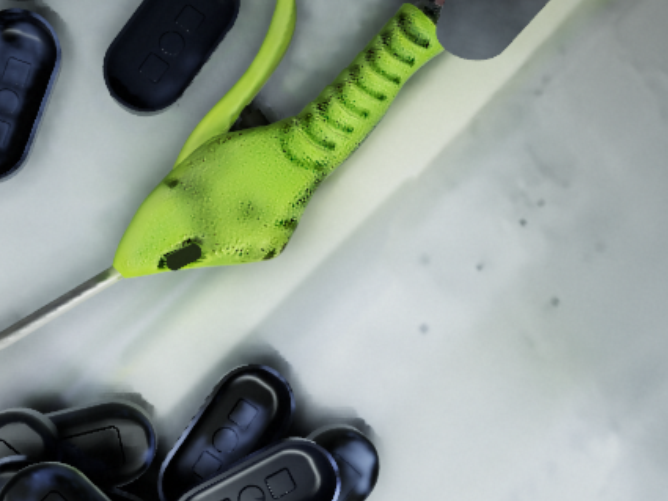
Query: Is the spot at pixel (577, 355) set back farther from the camera than the green air blow gun located at (245, 187)? Return a boolean.
Result: True
Query: Need depth of the spot at pixel (106, 101) from the camera.
Result: ~30.2 centimeters.
Query: How far would I have to move to get from the green air blow gun located at (245, 187) to the spot at pixel (52, 44) in a straight line?
Result: ~8.2 centimeters.
